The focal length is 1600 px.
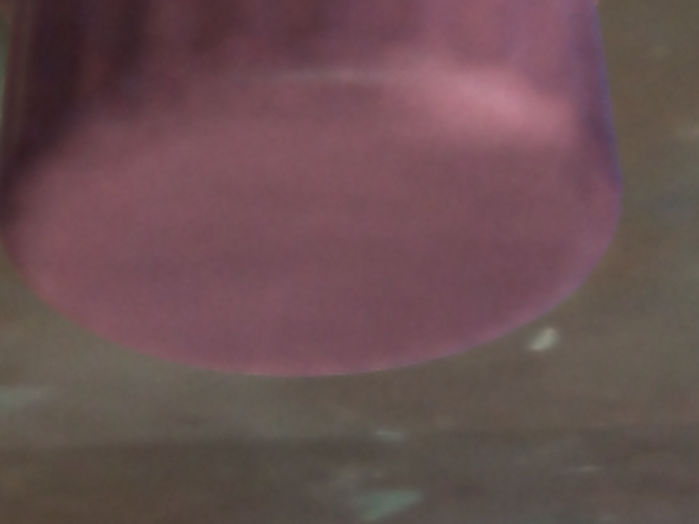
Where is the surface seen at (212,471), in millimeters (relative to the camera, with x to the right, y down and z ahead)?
(-63, 96, 738)

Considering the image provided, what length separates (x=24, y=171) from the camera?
0.126m

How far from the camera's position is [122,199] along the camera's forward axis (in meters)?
0.128

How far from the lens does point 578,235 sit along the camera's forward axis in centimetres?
13.5

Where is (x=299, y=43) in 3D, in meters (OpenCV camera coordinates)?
(-0.004, -0.016, 0.115)

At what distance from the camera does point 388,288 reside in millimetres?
143

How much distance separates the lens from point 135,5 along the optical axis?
121mm

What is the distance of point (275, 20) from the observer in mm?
116

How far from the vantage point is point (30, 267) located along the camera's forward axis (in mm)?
137

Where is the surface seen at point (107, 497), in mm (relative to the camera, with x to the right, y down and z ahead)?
(-115, 112, 763)

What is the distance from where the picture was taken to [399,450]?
722mm

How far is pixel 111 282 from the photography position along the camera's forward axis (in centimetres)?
14.0
